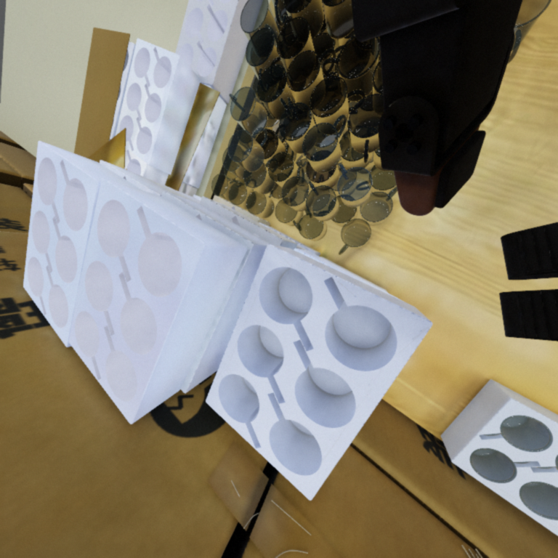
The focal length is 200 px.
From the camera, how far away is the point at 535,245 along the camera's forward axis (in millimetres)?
92

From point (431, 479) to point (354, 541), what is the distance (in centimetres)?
19.5

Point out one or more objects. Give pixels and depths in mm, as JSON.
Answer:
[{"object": "mug", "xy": [246, 145], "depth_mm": 393}, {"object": "white foam tray", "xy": [355, 339], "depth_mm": 213}]

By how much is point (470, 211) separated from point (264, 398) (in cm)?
45.2

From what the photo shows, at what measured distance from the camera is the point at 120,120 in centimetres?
47.8

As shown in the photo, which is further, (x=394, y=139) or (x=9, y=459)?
(x=9, y=459)

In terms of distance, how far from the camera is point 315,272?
0.175 m

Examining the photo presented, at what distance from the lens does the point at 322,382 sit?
0.761 ft

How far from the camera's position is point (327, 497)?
230 millimetres

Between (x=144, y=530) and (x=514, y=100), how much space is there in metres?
0.706

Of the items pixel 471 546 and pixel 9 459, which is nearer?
pixel 9 459

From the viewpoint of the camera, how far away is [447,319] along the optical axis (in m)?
0.369

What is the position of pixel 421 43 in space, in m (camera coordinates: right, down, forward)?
(0.036, -0.060, 0.050)

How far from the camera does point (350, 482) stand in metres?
0.257

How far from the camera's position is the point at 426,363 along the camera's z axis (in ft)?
1.272

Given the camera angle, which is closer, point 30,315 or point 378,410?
point 30,315

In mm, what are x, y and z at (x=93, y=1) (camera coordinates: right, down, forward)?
(-639, -954, 673)

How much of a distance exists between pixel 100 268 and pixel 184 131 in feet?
1.386
